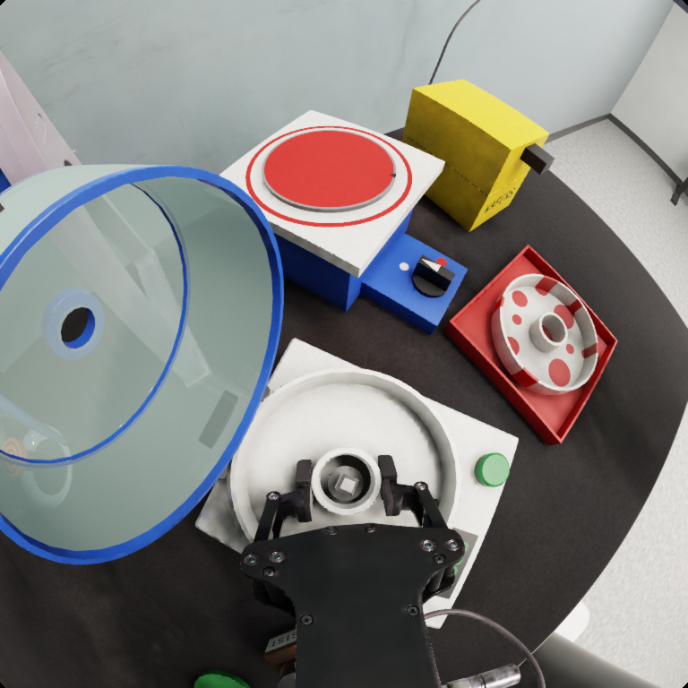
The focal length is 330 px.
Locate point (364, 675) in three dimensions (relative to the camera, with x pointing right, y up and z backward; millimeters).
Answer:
(6, -98, -63)

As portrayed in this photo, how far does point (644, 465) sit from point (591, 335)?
176mm

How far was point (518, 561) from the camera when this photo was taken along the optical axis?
0.23 meters

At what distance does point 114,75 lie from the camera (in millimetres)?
297

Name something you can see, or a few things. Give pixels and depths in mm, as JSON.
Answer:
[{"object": "stained liner", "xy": [543, 306], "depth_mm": 314}, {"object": "yellow box", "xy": [480, 167], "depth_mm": 281}]

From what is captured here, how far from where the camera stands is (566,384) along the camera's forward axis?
11.11 inches

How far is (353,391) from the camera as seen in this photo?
0.20m

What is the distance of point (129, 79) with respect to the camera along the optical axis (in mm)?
321

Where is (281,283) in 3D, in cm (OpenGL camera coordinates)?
(-2.7, 2.6, -14.2)

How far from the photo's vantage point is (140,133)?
41.7 cm

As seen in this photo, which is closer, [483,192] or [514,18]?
[483,192]

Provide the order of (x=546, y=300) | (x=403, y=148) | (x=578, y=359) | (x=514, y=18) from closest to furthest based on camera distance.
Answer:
(x=403, y=148) → (x=578, y=359) → (x=546, y=300) → (x=514, y=18)

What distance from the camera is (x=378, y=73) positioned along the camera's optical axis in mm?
619

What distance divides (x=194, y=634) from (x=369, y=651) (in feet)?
0.79

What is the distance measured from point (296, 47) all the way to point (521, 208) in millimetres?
512

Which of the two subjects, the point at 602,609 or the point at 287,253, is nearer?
the point at 287,253

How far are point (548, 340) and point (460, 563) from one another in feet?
0.70

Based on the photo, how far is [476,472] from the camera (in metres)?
0.20
